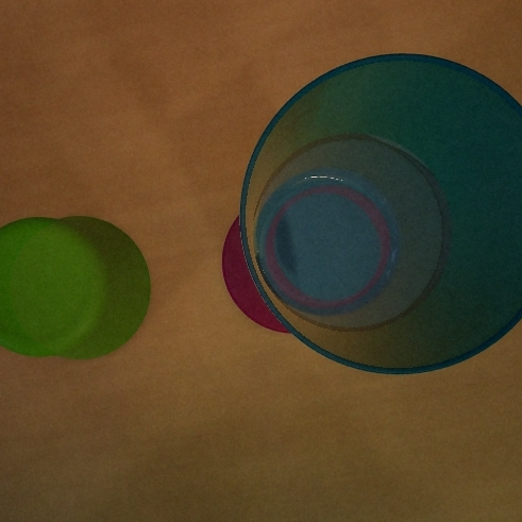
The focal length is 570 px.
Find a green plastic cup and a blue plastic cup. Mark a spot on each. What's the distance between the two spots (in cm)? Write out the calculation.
Green plastic cup: at (97, 279), depth ≈ 22.1 cm
Blue plastic cup: at (455, 203), depth ≈ 17.5 cm
Difference across the image ≈ 11.9 cm
Depth difference = 22.1 - 17.5 = 4.6 cm
Straight-line distance = √(difference across the image² + depth difference²) = √(11.9² + 4.6²) = 12.8 cm
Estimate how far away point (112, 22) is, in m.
0.30
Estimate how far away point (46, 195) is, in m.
0.30
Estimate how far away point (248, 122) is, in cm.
30.1
